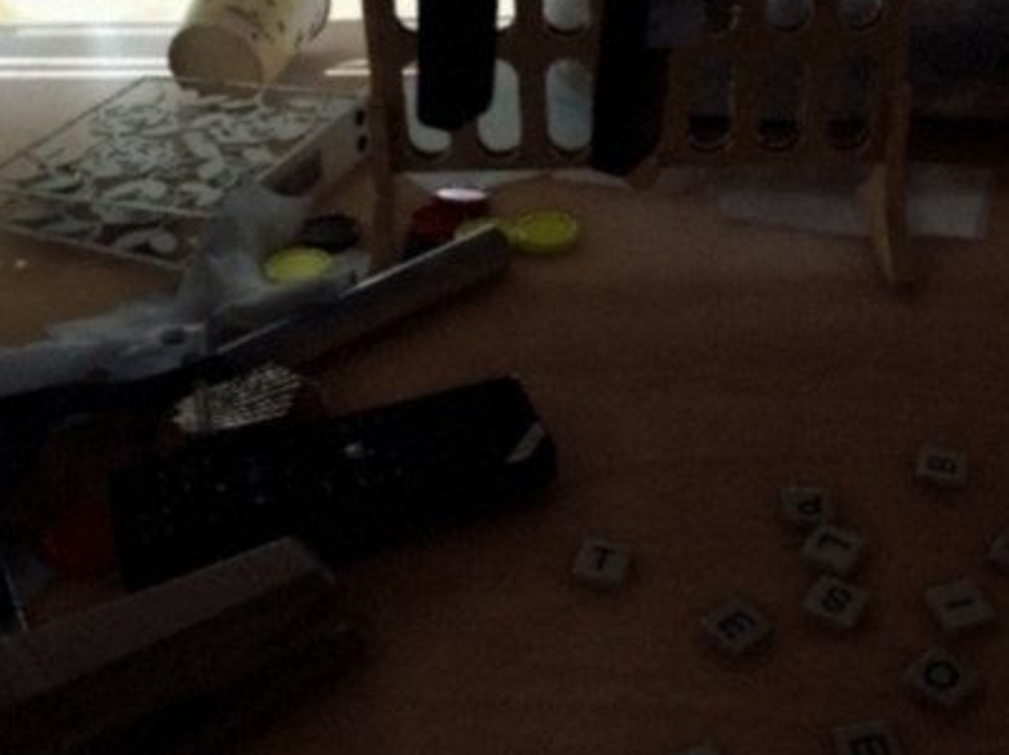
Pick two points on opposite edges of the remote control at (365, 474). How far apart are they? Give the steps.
Physical span: about 16.0 cm
Edge pixels: (113, 535), (548, 431)
Span in the image = sqrt((548 - 113)^2 + (535 - 431)^2) = 447 px
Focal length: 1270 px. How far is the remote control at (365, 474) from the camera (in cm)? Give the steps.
Distance from the camera = focal length * physical span / span in the image = 1270 * 16.0 / 447 = 45.5 cm
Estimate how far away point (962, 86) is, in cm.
71.2
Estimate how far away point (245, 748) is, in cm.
40.1
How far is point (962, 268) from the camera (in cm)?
64.6
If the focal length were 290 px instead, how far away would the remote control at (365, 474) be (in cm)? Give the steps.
Distance from the camera = focal length * physical span / span in the image = 290 * 16.0 / 447 = 10.4 cm
